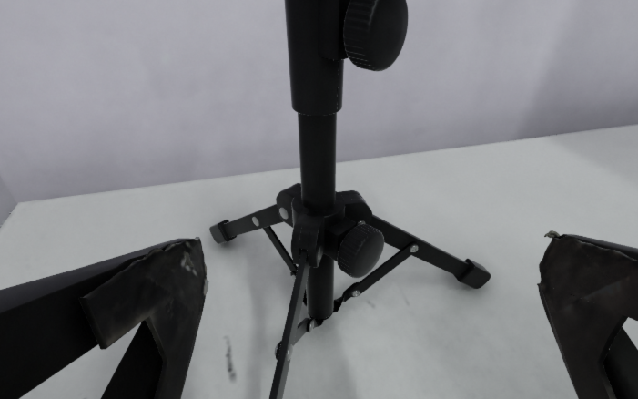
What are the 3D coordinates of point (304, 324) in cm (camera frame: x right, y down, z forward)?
(-0.6, 5.9, 16.4)

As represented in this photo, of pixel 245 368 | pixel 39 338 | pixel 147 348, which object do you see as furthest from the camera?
pixel 245 368

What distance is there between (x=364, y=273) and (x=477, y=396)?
0.084 m

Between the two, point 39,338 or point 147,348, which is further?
point 147,348

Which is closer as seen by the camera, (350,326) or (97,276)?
(97,276)

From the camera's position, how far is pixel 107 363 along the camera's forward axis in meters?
0.181

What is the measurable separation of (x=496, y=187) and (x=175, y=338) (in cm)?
30.9

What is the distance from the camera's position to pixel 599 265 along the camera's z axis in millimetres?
61

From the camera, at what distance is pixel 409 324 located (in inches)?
7.65

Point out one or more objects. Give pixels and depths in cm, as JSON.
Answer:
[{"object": "black microphone tripod stand", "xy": [336, 22], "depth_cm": 10.3}]

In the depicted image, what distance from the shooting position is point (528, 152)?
0.369m

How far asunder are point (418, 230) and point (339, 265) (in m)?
0.140

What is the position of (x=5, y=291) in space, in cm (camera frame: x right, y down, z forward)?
(-3.7, 1.1, 4.5)

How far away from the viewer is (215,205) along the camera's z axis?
0.295 m

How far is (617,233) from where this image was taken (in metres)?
0.257

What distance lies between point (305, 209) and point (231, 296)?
0.321 feet

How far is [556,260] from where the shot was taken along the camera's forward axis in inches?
2.87

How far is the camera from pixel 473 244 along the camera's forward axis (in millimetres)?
249
